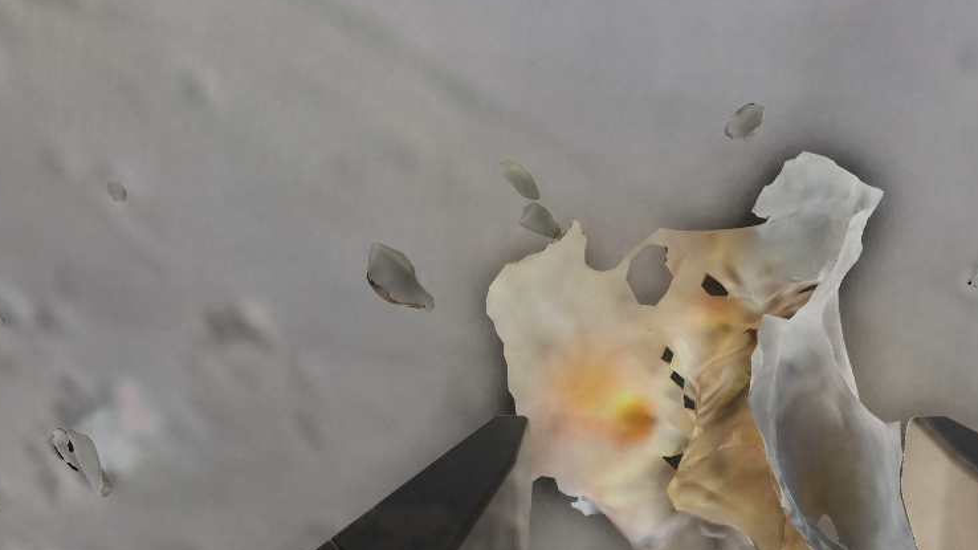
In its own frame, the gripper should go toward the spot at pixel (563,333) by 2 cm to the left and 1 cm up.
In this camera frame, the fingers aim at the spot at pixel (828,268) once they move up.
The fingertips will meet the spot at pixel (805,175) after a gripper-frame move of 1 cm to the right, 3 cm up and 1 cm forward.
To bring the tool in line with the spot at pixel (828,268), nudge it right.
